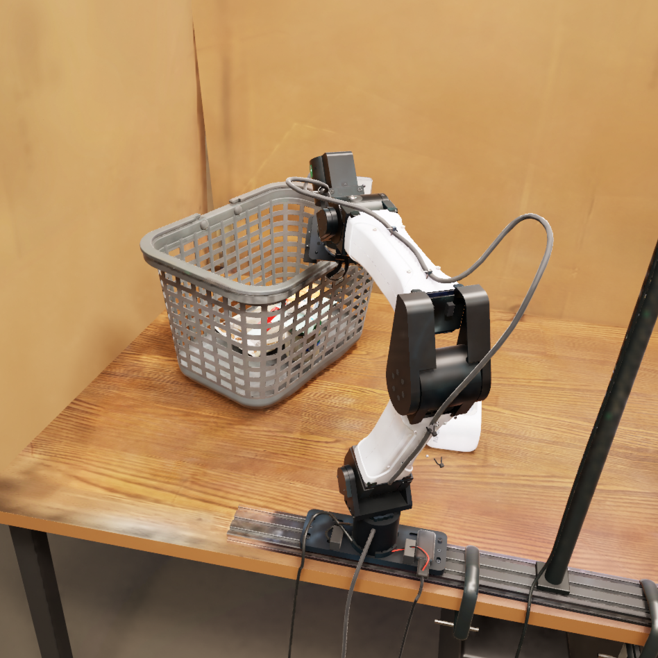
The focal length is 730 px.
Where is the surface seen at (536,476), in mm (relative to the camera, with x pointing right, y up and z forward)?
(337, -240, 1182)

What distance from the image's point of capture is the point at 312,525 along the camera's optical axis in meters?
1.020

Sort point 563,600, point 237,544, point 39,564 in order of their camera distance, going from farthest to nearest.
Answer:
point 39,564 → point 237,544 → point 563,600

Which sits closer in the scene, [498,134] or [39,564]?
[39,564]

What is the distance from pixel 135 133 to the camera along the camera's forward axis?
4.298ft

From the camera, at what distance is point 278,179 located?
5.212 feet

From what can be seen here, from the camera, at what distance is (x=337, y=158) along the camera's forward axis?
36.86 inches

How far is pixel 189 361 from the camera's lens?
1291 mm

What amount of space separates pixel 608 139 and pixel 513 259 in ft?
1.012

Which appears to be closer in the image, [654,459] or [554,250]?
[654,459]

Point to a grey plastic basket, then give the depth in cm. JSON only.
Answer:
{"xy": [271, 387], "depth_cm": 123.9}

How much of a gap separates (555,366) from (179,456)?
0.768m

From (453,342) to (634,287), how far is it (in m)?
0.413

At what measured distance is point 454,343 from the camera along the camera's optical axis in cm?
151.5

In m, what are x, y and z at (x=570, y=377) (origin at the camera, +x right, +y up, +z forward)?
(0.477, -0.095, 1.433)

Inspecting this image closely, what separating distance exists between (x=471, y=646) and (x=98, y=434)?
74.4cm

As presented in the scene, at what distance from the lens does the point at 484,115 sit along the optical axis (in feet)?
4.707

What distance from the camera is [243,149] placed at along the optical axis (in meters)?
1.562
